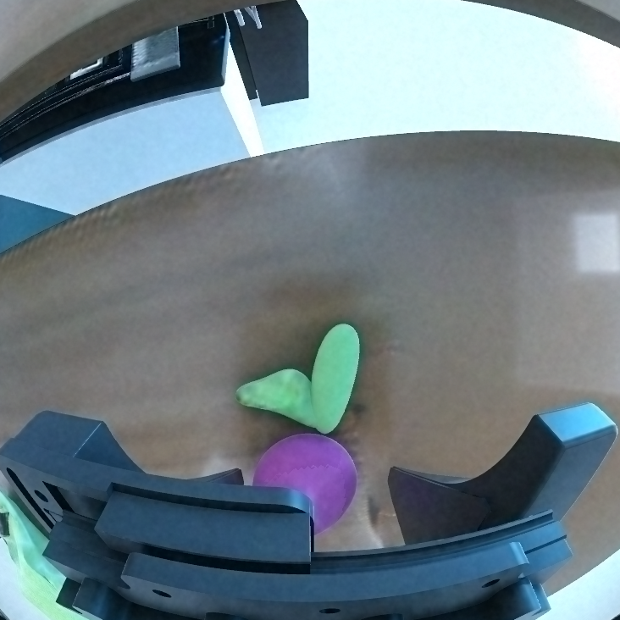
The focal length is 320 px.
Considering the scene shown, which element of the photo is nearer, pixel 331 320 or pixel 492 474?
pixel 492 474

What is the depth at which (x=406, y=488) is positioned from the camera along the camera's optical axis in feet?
0.386

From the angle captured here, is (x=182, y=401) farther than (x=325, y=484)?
Yes

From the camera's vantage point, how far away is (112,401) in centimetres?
16.0

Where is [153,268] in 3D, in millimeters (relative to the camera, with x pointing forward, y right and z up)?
(155, -82, 21)

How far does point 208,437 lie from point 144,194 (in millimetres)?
137

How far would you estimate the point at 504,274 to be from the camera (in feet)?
0.508

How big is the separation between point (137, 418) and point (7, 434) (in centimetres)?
14.7

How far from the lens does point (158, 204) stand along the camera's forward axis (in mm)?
152

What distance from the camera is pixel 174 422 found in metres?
0.161

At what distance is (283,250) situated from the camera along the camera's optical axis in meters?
0.154

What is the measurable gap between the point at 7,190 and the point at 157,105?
0.414 meters

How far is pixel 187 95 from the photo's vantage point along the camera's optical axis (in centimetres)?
31.3

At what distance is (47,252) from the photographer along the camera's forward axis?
15.4cm

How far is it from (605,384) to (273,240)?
247 mm

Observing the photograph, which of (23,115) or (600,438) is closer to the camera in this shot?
(600,438)

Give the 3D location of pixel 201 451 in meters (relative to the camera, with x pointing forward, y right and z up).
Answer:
(0.162, -0.061, -0.079)

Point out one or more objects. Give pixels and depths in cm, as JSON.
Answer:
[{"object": "purple toy vegetable", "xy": [335, 382], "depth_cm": 14.0}]
